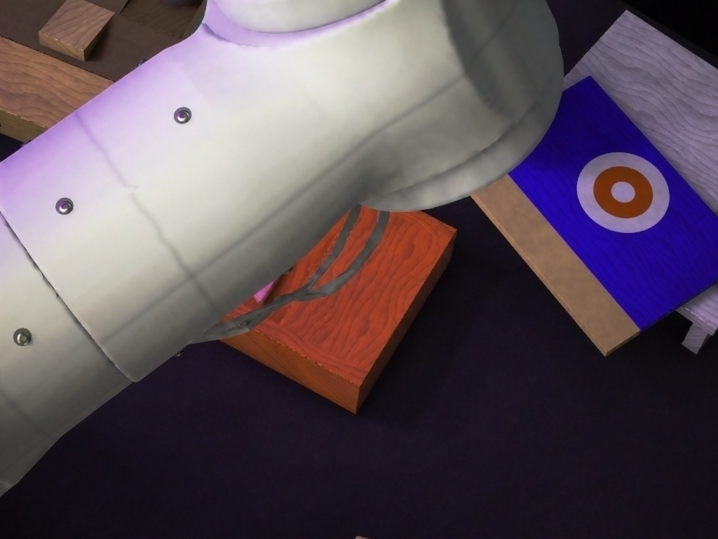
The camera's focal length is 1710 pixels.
**How far from the camera would you say point (434, 209) is?
(1) 1.189 metres (2) 2.284 metres**
1

**How far from the camera would you say point (331, 460) is?
(1) 1.097 metres (2) 0.552 metres**
1

**How far from the camera would you say point (382, 71) is?
(1) 0.569 metres (2) 2.378 metres (3) 1.164 metres (4) 0.279 metres**
1

**How far from the camera would you say point (156, 157) is?
(1) 0.787 metres (2) 0.562 metres**
2

**How far from the camera would you say point (549, 281) is?
(1) 1.670 metres (2) 1.102 metres**
2

**How far from the camera would you say point (321, 429) is?
(1) 1.107 metres (2) 0.690 metres**
1

